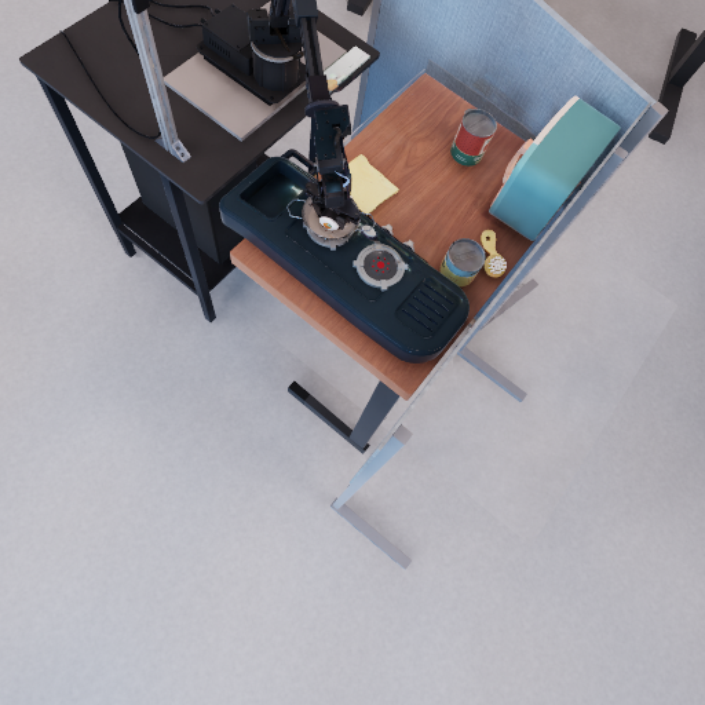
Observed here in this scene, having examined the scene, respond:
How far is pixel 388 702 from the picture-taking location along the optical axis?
1364 millimetres

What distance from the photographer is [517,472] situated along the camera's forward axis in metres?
1.612

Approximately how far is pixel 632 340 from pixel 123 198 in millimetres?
1732

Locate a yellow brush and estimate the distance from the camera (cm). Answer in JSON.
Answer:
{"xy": [493, 265], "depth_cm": 97.9}

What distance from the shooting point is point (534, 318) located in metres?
1.805

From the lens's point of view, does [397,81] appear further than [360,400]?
No

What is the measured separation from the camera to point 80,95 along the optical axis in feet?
3.404

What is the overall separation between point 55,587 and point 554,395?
1480 mm

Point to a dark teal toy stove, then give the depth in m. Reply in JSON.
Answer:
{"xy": [384, 287], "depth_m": 0.907}

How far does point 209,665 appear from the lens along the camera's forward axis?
1.346 metres

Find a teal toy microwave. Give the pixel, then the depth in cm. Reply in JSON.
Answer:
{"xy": [569, 160], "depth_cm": 91.6}

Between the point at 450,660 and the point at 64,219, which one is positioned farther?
the point at 64,219

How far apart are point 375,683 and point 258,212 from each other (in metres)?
1.174

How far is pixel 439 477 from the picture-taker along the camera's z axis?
1.581 m

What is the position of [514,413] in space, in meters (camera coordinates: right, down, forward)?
(0.494, 0.187, 1.677)

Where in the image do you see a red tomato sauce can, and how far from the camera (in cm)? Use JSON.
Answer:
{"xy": [466, 146], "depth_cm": 103.7}

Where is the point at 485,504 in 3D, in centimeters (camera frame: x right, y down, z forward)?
(37.9, 43.4, 156.7)

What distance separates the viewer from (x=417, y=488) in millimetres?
1562

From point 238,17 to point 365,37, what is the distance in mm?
1294

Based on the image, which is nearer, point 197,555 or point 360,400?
point 197,555

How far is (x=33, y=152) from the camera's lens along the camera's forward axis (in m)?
1.803
